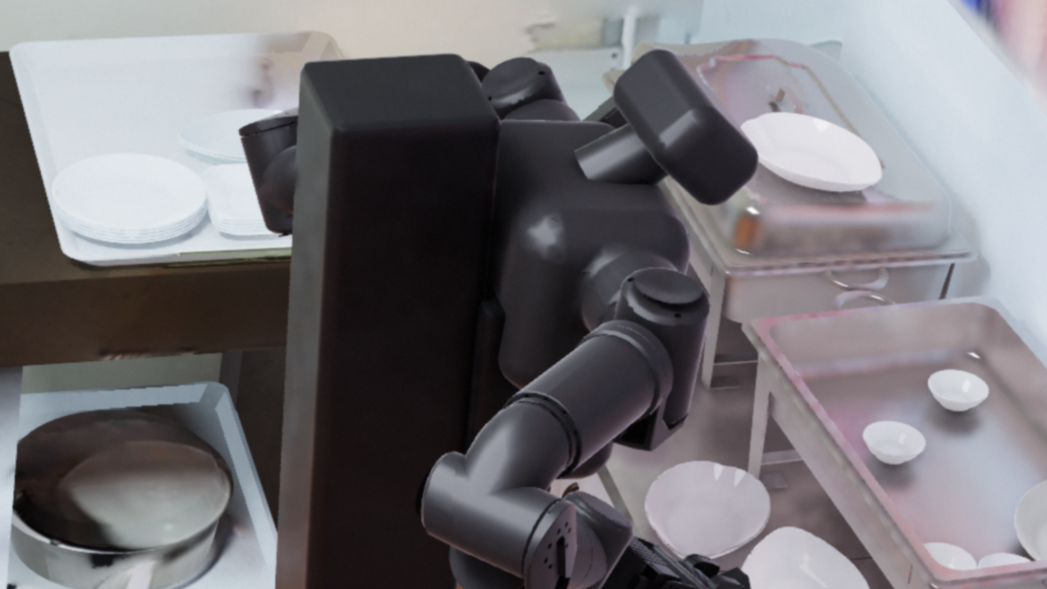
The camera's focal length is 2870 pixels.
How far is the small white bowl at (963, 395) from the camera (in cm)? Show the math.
Real span ~ 7.2 cm
Edge pixels: (930, 390), (989, 390)
Span in the image = 989 - 930 = 59 px
Distance = focal length * real span / span in the image = 2870 * 7.2 / 59 = 350.2 cm
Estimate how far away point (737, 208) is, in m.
3.452
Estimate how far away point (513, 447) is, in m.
2.457
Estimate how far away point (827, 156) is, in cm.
356.0
